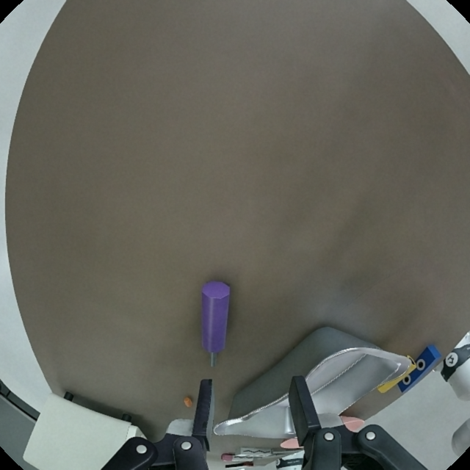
Query: Hey, is the hand aimed at the punch at (213,335) to within about 1 centimetre?
Options: Yes | No
Result: No
Query: Gripper-to-point at (149,29) alignment offset, please.
Options: 6.7 centimetres left; 22.4 centimetres up | 6.7 centimetres left; 22.4 centimetres down | 6.7 centimetres right; 22.4 centimetres up | 6.7 centimetres right; 22.4 centimetres down
Result: 6.7 centimetres left; 22.4 centimetres up
Query: Determine the left-right offset of the point at (49,338) from the fingertips.
Options: 27.8 centimetres left | 27.8 centimetres right
Result: 27.8 centimetres left
Query: The point at (211,274) is how far from the camera?
Options: 16.2 centimetres | 32.9 centimetres
Result: 16.2 centimetres
Query: Left or right: which way must the jaws travel to line up with the point at (211,274)?
Options: right | left
Result: left
Query: Robot self-check: advance 8 centimetres in gripper direction; still short of the punch at (213,335)?
Options: No | Yes
Result: No
Query: Is it an upward or downward move in the gripper's image to point at the point at (211,274)?
Options: down | up
Result: up
